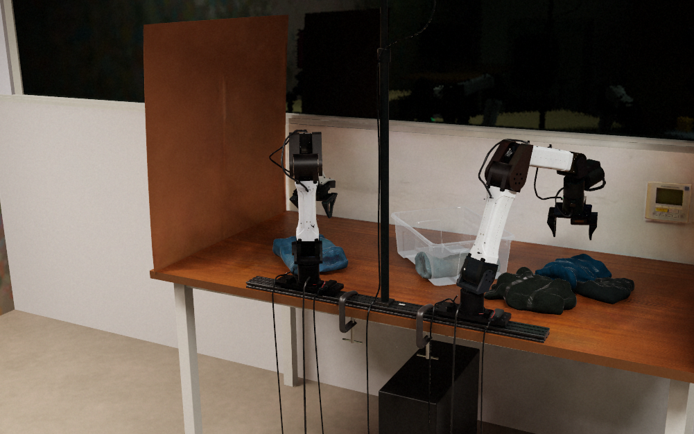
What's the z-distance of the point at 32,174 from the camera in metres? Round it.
3.9 metres.
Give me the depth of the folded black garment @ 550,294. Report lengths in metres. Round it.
2.2 metres.
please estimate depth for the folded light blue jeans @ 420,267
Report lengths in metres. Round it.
2.5 metres.
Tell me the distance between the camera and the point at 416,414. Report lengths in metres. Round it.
2.4 metres.
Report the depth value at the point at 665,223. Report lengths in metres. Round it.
2.6 metres.
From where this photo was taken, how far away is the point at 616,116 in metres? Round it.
2.6 metres.
